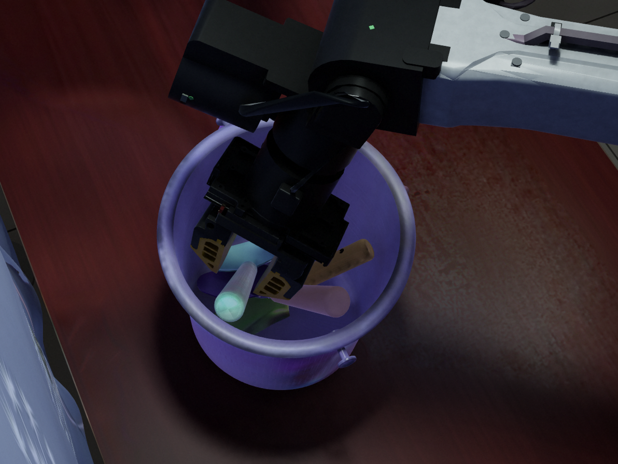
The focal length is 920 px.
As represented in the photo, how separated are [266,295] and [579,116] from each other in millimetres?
293

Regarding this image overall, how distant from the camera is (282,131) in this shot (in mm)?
584

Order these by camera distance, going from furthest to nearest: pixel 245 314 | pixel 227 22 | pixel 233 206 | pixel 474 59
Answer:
pixel 245 314, pixel 233 206, pixel 227 22, pixel 474 59

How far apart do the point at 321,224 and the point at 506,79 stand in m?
0.203

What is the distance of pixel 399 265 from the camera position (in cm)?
70.9

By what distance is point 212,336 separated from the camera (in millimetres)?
740

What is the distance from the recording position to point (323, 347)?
67.1 cm

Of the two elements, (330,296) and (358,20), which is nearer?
(358,20)

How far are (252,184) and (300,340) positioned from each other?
127mm

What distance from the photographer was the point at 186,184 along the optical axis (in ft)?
2.385

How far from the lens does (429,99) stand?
503mm

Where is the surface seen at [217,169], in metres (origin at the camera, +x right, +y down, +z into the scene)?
(-0.063, -0.043, 0.637)

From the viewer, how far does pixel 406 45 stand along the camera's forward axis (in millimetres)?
491

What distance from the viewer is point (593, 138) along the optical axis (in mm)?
511

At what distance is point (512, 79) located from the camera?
0.485 meters

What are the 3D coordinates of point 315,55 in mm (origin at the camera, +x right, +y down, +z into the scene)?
(4, -106, 552)

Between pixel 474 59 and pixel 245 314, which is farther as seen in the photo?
pixel 245 314

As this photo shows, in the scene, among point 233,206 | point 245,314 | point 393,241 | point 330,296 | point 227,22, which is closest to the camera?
point 227,22

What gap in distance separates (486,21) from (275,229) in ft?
0.691

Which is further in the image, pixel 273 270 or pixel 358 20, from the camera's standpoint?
pixel 273 270

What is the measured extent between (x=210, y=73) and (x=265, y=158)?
3.06 inches

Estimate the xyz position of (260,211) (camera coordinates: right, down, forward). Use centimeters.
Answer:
(-3.3, -1.4, 62.4)

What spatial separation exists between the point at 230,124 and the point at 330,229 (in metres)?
0.156
